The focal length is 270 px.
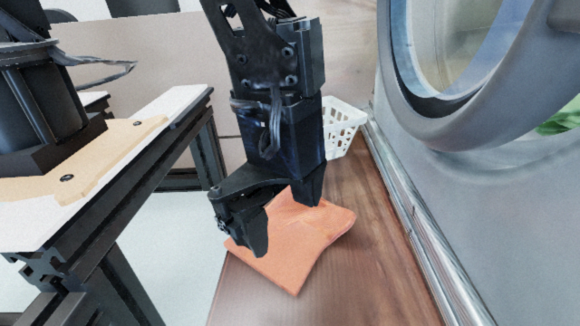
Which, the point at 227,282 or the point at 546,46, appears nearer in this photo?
the point at 546,46

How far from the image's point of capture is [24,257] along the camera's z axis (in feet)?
0.56

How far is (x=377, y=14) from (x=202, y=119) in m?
0.27

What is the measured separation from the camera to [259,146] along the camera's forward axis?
142mm

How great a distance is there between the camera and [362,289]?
0.701ft

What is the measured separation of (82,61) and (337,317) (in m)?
0.28

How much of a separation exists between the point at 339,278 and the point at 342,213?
5.9 centimetres

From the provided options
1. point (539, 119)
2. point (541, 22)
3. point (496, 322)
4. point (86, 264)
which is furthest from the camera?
point (86, 264)

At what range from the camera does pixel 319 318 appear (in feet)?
0.65

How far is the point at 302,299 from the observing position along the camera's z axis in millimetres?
211

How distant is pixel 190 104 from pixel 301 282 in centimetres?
26.6

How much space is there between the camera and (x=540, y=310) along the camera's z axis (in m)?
0.12

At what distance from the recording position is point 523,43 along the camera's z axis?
94 mm

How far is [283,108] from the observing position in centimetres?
13.0

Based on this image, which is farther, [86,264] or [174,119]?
[174,119]

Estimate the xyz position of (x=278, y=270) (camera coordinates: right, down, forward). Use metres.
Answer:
(-0.010, 0.091, 0.227)

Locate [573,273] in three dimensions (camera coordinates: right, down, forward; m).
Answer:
(0.109, 0.043, 0.103)

